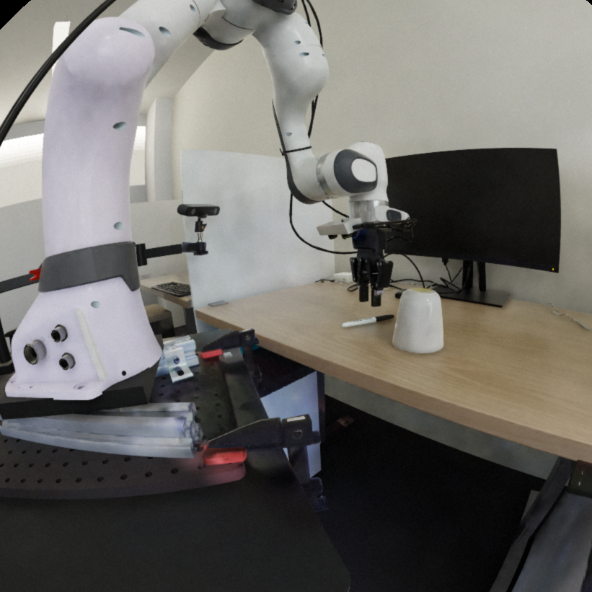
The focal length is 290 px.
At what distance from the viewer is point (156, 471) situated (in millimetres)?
206

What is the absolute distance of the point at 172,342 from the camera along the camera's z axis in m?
0.432

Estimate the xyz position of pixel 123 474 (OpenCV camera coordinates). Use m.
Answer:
(-0.159, 0.157, 0.197)

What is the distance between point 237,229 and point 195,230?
0.274 metres

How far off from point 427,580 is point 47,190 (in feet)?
3.968

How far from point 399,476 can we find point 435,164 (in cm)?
121.4

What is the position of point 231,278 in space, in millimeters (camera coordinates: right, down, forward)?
(-229, -63, 1016)

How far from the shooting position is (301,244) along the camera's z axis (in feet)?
4.032

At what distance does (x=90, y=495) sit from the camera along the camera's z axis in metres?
0.173

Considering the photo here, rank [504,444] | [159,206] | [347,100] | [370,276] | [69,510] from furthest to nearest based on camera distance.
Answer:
[159,206], [347,100], [504,444], [370,276], [69,510]

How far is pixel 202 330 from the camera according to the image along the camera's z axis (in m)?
0.959

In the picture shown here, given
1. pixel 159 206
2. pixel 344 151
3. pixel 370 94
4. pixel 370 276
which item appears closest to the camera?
pixel 344 151

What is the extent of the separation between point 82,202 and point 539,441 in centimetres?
56.0

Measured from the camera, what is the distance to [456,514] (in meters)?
0.745

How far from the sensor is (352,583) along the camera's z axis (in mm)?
561

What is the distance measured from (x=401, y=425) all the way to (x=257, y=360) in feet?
2.904

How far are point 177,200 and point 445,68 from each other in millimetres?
1873

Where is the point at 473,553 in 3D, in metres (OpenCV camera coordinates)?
(0.583, 0.837, 0.560)

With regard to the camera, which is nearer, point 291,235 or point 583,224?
point 583,224

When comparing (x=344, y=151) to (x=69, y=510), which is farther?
(x=344, y=151)

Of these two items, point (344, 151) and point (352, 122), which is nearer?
point (344, 151)

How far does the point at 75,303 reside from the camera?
0.231 m

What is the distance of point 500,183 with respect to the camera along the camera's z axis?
0.683 m
